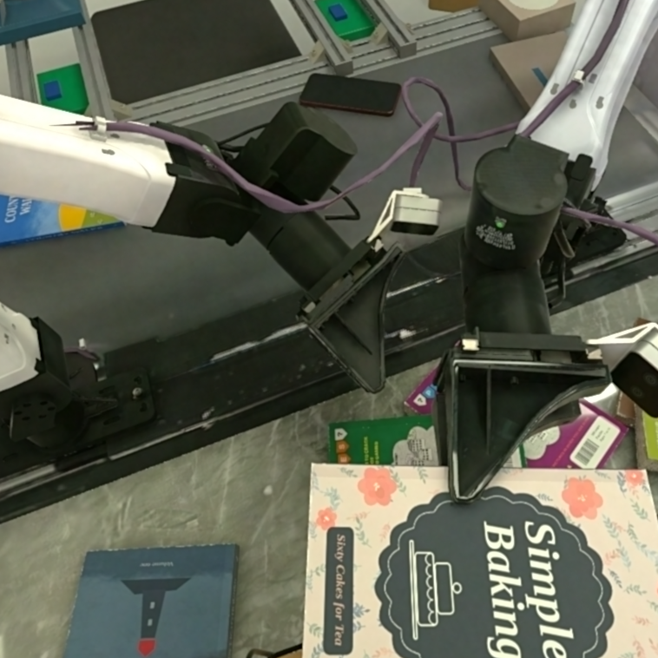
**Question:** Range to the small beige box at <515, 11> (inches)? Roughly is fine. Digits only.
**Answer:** 37

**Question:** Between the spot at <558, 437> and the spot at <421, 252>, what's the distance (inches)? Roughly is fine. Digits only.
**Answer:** 12

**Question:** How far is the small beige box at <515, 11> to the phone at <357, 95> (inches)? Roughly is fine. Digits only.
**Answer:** 12

